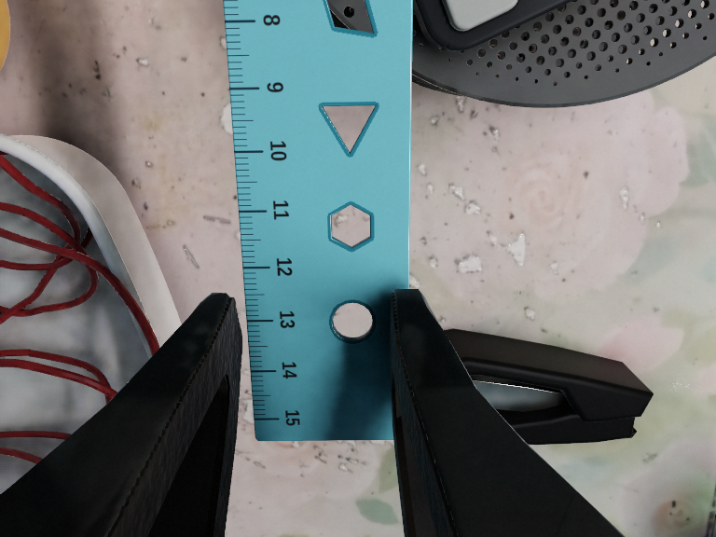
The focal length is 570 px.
Looking from the camera, how much further away is the red cable at (x=65, y=258) than the light blue ruler at (x=286, y=131)?
160 millimeters
Let me know whether point (x=696, y=237) is farther from the camera than 200 millimeters.
yep
what depth is point (x=257, y=172) at
96 millimeters
In this picture, how far from the camera is point (x=113, y=40)?
240 millimeters
checking depth order, point (x=172, y=86) or point (x=692, y=278) nearer the camera?
point (x=172, y=86)
